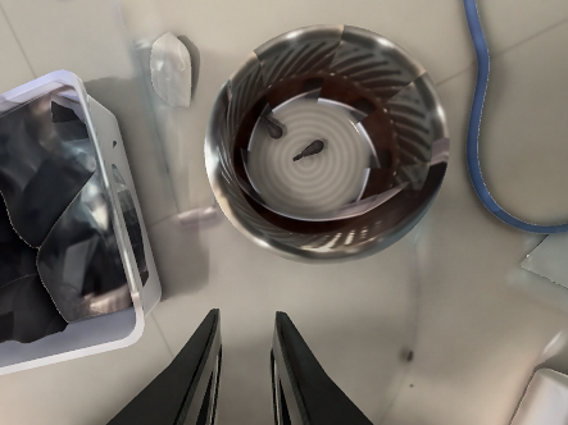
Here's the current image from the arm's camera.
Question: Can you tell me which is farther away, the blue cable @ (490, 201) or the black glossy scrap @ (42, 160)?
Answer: The blue cable.

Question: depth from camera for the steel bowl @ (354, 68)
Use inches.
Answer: About 8.2 inches.

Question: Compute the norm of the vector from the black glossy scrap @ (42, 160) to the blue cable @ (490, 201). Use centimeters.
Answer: About 38.9 centimeters.

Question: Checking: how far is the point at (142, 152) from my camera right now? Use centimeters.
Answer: About 22.3 centimeters.

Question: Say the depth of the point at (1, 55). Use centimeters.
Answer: About 19.8 centimeters.

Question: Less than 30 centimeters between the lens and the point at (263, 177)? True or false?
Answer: True.

